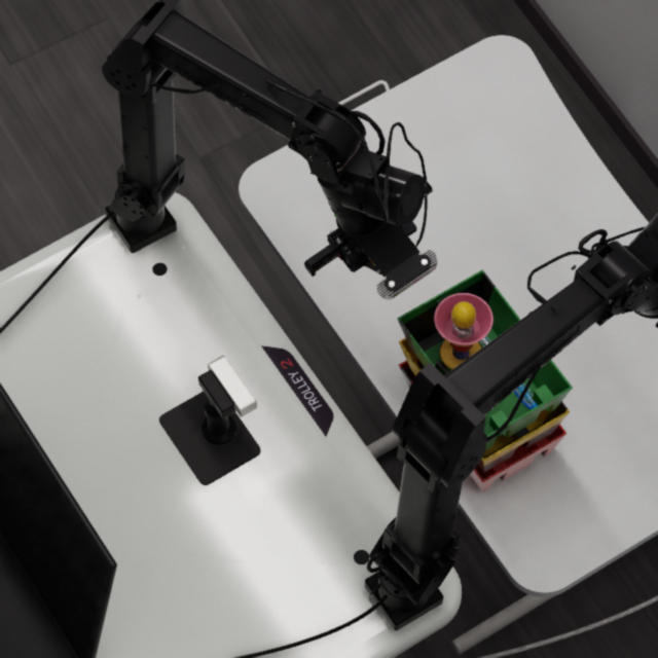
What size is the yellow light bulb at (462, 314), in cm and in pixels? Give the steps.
Actual span ~ 3.1 cm
Edges: (454, 305), (472, 324)
Apparent span = sqrt((472 - 454)**2 + (324 - 305)**2) = 26 px
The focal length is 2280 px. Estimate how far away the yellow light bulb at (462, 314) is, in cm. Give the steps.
Distance from the camera = focal length * actual span / apparent span = 2280 * 3.1 / 26 = 271.8 cm
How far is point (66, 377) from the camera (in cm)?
281.5
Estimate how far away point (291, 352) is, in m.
2.832
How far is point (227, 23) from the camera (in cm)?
397.7
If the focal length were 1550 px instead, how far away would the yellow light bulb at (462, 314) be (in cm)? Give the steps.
Distance from the camera = focal length * actual span / apparent span = 1550 * 3.1 / 26 = 184.8 cm
